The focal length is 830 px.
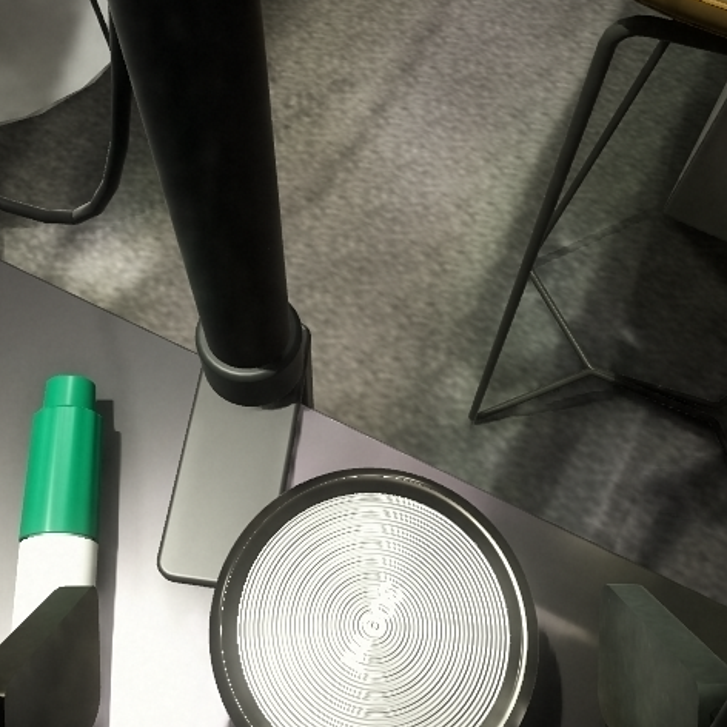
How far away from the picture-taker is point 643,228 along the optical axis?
1281 millimetres

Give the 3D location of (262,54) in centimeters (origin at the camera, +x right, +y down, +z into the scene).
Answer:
(-1.6, -4.8, 12.9)

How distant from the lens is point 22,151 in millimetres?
1326

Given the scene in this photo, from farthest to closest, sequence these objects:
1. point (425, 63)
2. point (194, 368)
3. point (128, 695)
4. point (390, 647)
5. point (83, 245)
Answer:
point (425, 63), point (83, 245), point (194, 368), point (128, 695), point (390, 647)

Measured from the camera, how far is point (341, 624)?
0.14 m

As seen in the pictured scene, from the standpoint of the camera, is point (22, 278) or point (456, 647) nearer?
point (456, 647)

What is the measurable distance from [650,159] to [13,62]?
1052 mm

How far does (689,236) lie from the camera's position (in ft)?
4.19

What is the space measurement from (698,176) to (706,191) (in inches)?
1.16

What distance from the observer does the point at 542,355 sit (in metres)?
1.18

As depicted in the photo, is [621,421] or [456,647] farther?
[621,421]

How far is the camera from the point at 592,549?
8.54 inches

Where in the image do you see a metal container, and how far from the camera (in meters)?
[327, 670], 0.138 meters

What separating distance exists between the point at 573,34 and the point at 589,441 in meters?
0.75

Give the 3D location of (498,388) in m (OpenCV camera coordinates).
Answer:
(0.186, 0.036, 1.158)

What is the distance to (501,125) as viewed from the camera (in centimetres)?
136.5

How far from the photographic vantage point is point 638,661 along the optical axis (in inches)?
4.58

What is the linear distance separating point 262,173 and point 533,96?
1343mm
